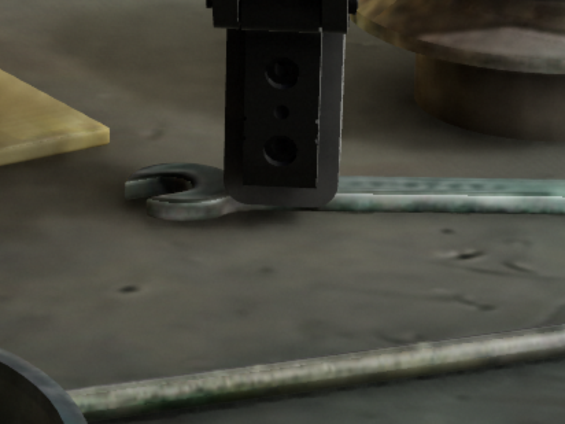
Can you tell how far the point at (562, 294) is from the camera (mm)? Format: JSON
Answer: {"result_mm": 572}
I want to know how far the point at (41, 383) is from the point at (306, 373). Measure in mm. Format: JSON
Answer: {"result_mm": 73}
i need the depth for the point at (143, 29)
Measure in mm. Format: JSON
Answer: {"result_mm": 714}
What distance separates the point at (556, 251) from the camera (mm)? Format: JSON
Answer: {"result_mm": 592}
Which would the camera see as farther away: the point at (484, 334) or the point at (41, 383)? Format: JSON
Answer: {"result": "point at (484, 334)"}
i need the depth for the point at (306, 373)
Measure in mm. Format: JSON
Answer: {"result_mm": 523}
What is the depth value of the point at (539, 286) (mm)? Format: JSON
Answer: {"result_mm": 575}
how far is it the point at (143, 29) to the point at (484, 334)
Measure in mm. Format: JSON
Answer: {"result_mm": 198}
